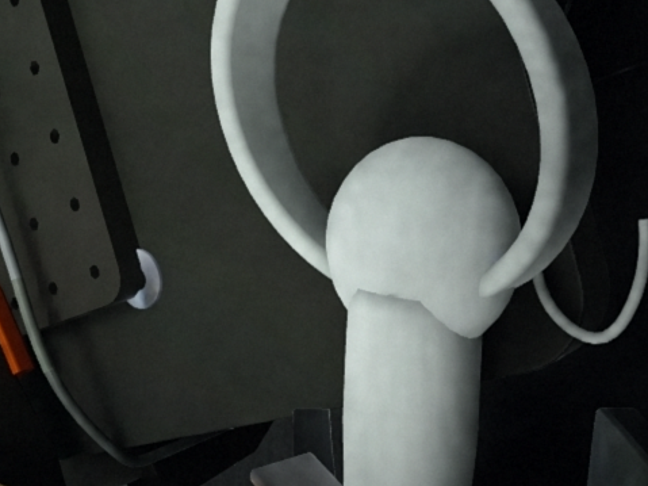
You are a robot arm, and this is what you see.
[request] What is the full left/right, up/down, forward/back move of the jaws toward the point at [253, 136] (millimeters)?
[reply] left 41 millimeters, then up 52 millimeters, then forward 73 millimeters
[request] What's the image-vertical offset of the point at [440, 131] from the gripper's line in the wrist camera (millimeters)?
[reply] up 51 millimeters
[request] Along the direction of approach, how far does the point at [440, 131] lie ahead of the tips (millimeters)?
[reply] ~96 millimeters
